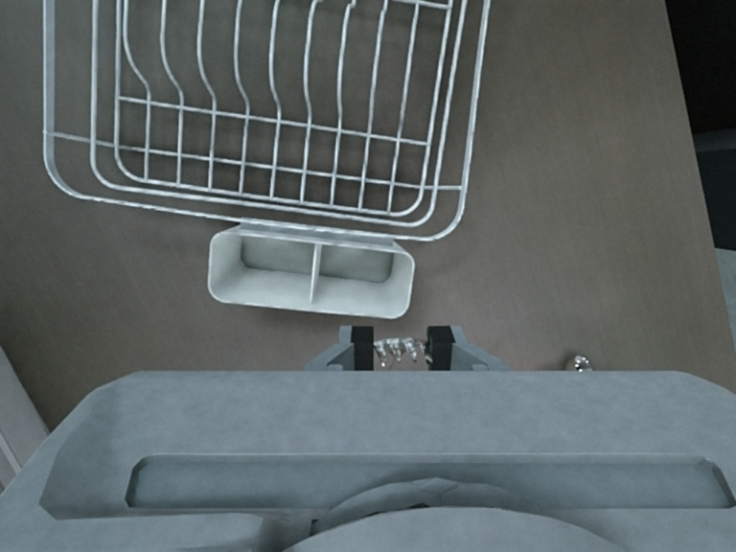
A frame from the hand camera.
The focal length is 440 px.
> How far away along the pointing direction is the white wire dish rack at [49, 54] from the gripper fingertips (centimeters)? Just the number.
15.2
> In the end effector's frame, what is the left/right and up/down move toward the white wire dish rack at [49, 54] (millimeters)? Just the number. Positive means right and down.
[-225, -126]
